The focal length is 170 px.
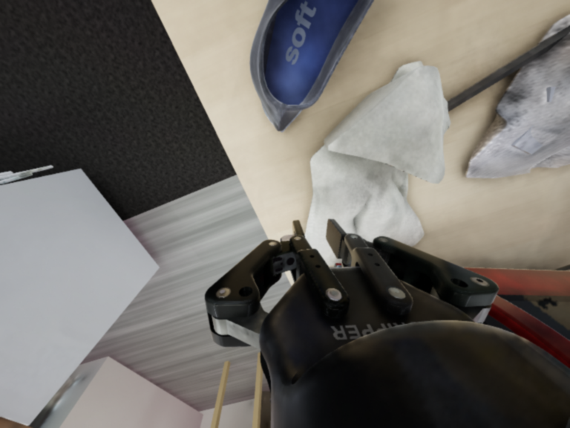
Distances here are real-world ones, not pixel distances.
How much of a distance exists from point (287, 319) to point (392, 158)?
0.136 meters

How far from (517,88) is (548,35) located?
43 mm

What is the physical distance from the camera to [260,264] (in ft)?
0.324

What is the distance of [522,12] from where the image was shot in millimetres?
162

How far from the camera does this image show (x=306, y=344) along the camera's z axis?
57mm

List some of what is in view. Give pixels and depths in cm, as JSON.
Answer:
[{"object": "dark grey sneaker", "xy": [291, 31], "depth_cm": 14.4}]

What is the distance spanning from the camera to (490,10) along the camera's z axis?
0.160 m

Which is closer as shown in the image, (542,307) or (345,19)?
(345,19)

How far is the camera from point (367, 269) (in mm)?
85

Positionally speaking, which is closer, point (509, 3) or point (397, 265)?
point (397, 265)

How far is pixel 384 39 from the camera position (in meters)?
0.165

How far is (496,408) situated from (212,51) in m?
0.247

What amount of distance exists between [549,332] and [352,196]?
19.2cm

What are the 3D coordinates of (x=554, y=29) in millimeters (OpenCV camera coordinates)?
(249, -170, 160)

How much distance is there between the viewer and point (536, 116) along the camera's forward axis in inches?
6.72

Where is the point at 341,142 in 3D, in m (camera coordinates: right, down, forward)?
(0.049, -0.062, 0.150)

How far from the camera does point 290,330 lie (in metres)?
0.061

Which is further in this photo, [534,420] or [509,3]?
[509,3]
